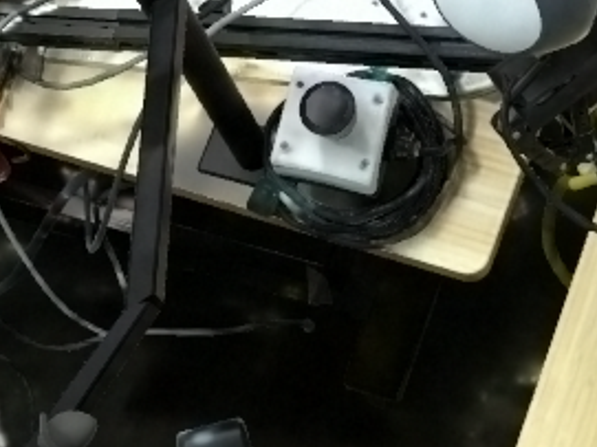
camera proximity pixel (527, 390) vs the emergency stop button box at (353, 144)	emergency stop button box at (353, 144)
more remote of pixel (56, 269) and pixel (239, 113)	pixel (56, 269)
direct distance pixel (527, 390)–pixel (239, 113) (m)	1.0
